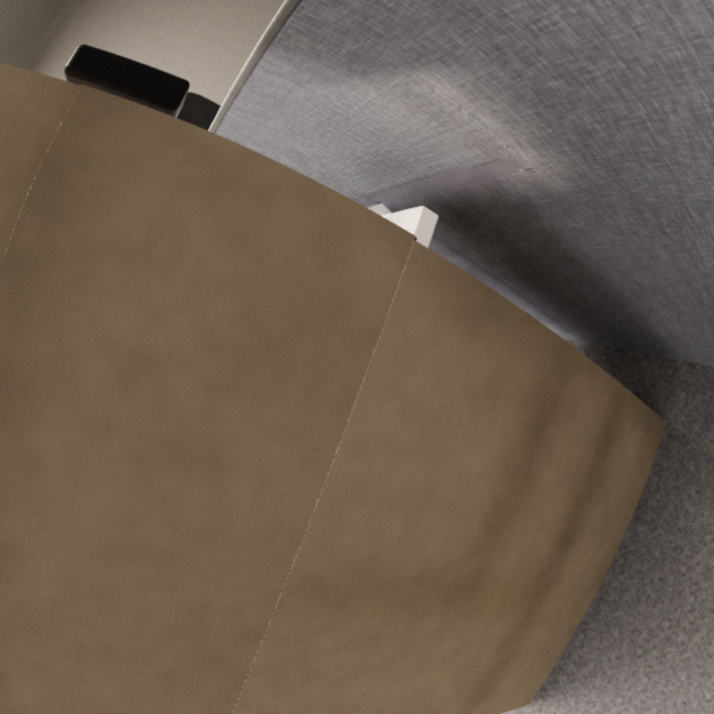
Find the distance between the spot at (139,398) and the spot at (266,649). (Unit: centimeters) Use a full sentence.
The spot at (266,649) lies at a distance from the spot at (139,398) of about 27.9 cm.
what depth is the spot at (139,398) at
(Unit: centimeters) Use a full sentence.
The spot at (139,398) lies at roughly 30.2 cm from the camera.
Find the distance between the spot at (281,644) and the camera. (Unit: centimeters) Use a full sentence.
The spot at (281,644) appears at a camera distance of 38.5 cm.
